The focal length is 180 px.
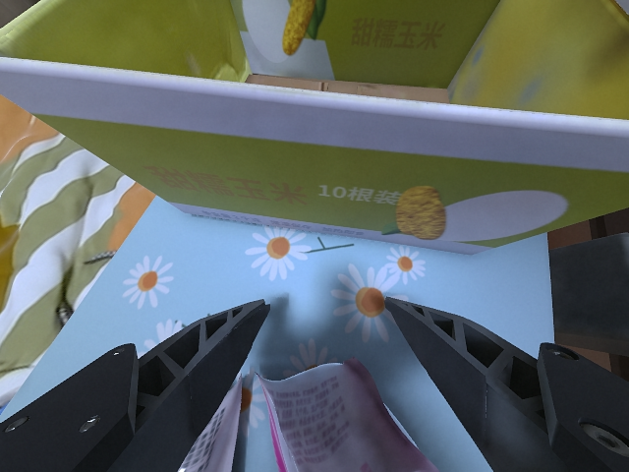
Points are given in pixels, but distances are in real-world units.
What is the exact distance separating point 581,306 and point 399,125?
353 mm

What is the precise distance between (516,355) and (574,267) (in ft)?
1.07

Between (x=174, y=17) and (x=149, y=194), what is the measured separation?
0.36m

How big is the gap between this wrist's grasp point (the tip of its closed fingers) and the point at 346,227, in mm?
72

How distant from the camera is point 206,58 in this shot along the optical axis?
7.50 inches

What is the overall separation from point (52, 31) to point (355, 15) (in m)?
0.26

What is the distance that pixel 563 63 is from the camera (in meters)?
0.12

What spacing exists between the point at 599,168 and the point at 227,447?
24.0cm

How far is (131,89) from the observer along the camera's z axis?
0.230 ft

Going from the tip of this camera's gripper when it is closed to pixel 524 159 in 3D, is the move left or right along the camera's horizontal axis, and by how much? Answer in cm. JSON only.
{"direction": "right", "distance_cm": 7.4}

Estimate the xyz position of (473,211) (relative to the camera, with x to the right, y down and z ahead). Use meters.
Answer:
(0.096, -0.015, 0.110)

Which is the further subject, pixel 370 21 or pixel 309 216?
pixel 370 21

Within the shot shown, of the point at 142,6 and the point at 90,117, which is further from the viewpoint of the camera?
the point at 142,6

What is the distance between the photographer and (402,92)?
24.9cm

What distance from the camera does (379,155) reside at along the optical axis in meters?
0.08

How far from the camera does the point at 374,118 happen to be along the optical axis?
64 mm

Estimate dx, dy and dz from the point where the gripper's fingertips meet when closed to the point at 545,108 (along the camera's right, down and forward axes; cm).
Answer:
(15.7, -13.5, 1.2)

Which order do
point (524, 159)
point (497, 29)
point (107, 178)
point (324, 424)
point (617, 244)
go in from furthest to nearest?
point (107, 178) > point (617, 244) > point (497, 29) > point (324, 424) > point (524, 159)

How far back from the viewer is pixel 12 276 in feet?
1.15

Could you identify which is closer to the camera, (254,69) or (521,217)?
(521,217)

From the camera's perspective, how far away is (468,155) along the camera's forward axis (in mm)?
73

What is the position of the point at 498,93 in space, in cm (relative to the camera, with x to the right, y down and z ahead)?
(17.4, -13.4, 17.2)

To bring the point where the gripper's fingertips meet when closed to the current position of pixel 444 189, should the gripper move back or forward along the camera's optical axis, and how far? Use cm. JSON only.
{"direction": "back", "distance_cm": 2.3}

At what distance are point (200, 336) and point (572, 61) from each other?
265 millimetres

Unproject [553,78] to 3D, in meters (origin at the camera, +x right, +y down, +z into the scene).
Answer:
(0.167, -0.110, 0.127)

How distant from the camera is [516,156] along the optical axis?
0.229 ft

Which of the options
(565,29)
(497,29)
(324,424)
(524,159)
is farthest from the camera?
(497,29)
